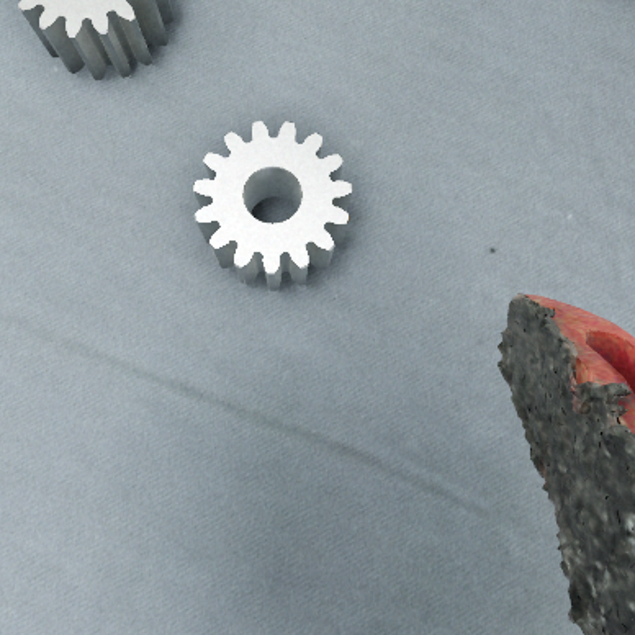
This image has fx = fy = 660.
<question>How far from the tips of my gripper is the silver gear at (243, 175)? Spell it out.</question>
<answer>four inches</answer>
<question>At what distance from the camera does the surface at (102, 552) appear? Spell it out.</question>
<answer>seven inches</answer>
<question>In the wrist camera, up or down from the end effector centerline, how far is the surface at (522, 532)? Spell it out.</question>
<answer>down four inches</answer>
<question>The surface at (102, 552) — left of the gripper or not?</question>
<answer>yes</answer>
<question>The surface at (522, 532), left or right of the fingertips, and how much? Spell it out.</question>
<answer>right three inches</answer>
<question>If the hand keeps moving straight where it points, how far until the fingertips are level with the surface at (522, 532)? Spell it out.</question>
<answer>two inches</answer>
